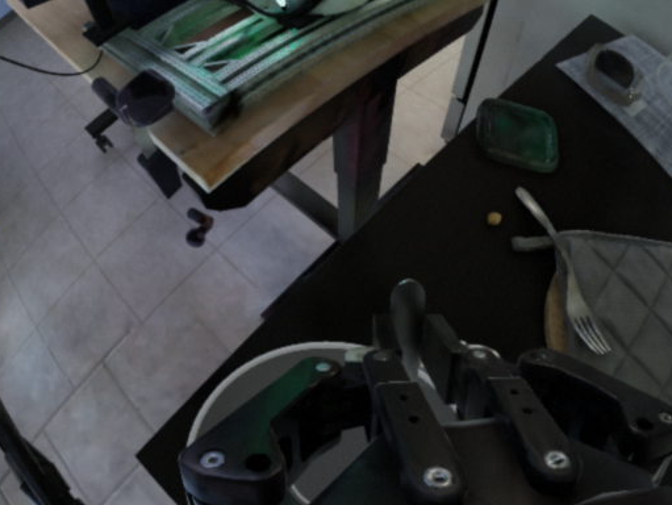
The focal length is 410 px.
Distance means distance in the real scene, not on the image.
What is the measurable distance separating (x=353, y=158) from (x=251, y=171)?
242 millimetres

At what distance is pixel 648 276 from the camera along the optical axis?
1.001 feet

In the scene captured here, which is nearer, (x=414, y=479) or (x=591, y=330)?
(x=414, y=479)

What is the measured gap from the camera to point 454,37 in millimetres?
631

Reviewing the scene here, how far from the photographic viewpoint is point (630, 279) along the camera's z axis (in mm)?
305

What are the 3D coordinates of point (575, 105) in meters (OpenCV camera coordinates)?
(0.294, -0.190, 0.427)

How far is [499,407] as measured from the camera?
8.7cm

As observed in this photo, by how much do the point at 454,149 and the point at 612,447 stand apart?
1.140ft

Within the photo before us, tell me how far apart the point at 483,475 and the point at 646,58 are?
750 millimetres

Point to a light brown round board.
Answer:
(556, 318)

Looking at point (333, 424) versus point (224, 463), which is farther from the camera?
point (333, 424)

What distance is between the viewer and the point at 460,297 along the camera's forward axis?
32.1 centimetres

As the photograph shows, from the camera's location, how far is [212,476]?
7.0cm

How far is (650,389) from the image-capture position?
0.855ft

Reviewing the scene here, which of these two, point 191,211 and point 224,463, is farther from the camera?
point 191,211

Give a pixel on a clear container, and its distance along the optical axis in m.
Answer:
(633,95), 0.400 m

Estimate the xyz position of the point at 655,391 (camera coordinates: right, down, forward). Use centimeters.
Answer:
(27.6, 11.1, 26.0)

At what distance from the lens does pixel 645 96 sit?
0.45 m

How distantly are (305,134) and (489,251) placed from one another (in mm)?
301
